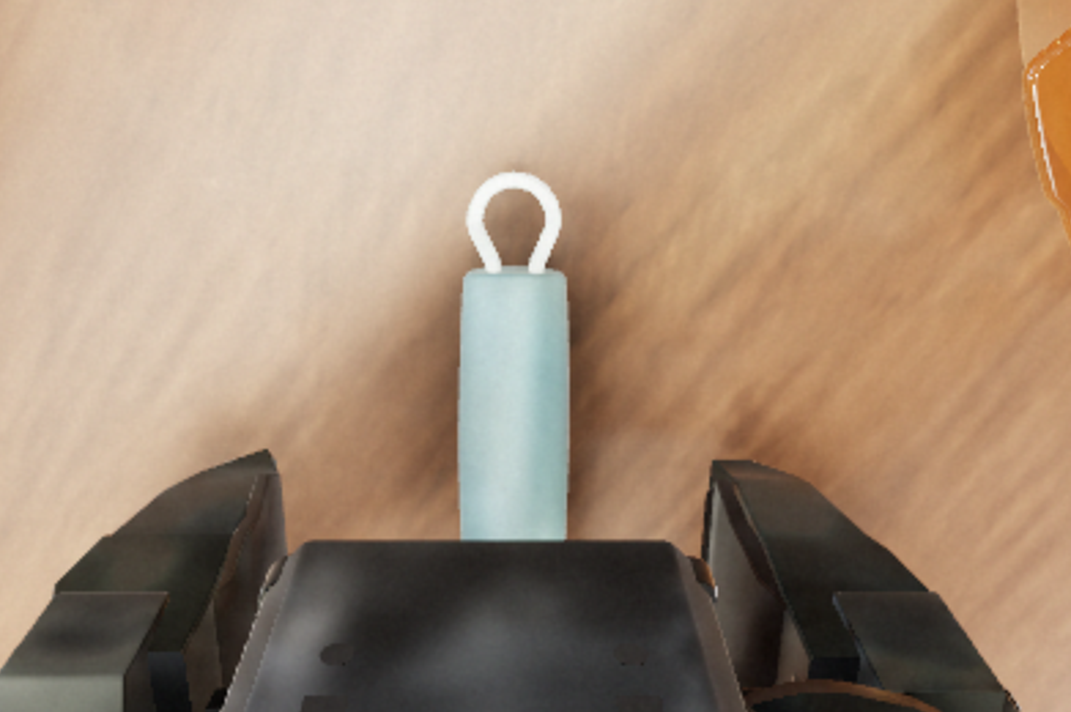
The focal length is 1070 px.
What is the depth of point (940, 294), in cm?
13.7
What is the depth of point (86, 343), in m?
0.14
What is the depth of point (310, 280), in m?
0.14
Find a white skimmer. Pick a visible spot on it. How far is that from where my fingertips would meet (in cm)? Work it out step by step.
Where the fingertips would meet: pixel (499, 538), depth ≈ 14.0 cm
White skimmer: pixel (527, 343), depth ≈ 12.8 cm
Forward = object depth - fingertip depth = 12.8 - 14.0 = -1.2 cm
Right of the fingertips ≈ 0.3 cm
Down from the fingertips ≈ -2.5 cm
Total distance = sqrt(forward^2 + right^2 + down^2) = sqrt((-1.2)^2 + 0.3^2 + (-2.5)^2) = 2.8 cm
